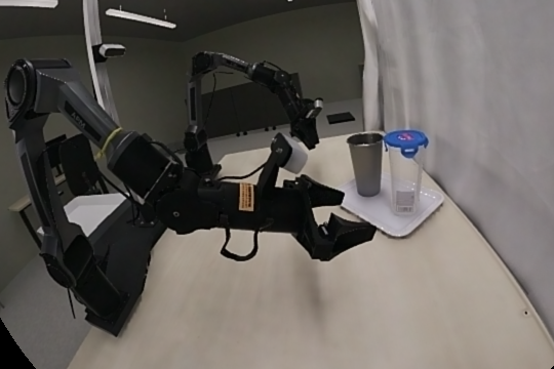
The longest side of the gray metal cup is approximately 0.161 m.
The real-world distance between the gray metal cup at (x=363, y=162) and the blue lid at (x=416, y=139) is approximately 0.145 m.
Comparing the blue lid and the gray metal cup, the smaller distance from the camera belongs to the blue lid.
